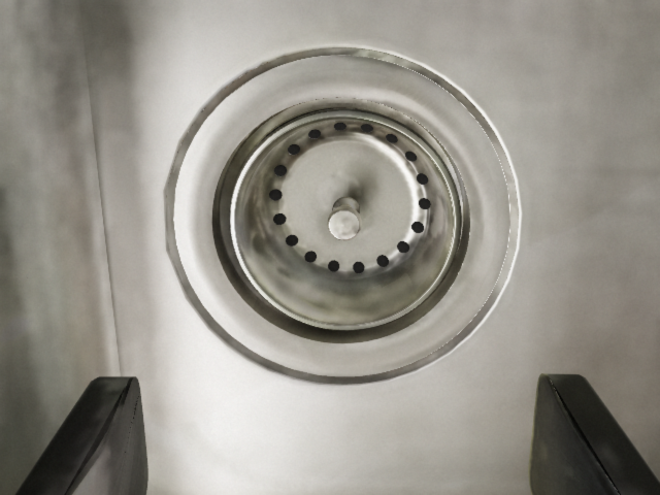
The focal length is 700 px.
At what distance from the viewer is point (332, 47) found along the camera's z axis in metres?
0.212

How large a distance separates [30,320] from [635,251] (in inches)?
7.99

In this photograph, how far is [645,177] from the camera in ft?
0.723

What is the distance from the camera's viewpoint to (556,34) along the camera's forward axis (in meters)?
0.207

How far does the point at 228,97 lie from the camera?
22.0 cm

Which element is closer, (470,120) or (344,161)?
(470,120)

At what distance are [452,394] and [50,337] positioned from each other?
0.143 m

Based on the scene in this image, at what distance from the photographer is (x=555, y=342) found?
241 millimetres

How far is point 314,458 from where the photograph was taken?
26.3 centimetres

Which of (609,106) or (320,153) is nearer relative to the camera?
(609,106)

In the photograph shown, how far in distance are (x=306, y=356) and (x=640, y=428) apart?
0.123 m

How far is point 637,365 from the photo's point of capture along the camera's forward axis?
24.3cm

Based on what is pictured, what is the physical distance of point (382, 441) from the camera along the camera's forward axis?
25.9cm

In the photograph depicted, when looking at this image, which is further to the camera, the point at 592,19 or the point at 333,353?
the point at 333,353

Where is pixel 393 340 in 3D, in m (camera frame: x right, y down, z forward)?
(0.022, 0.033, 0.246)

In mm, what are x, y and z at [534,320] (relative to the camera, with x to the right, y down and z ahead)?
(70, 25, 239)

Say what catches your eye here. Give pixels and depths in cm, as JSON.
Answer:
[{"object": "sink drain strainer", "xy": [331, 255], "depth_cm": 26.6}]
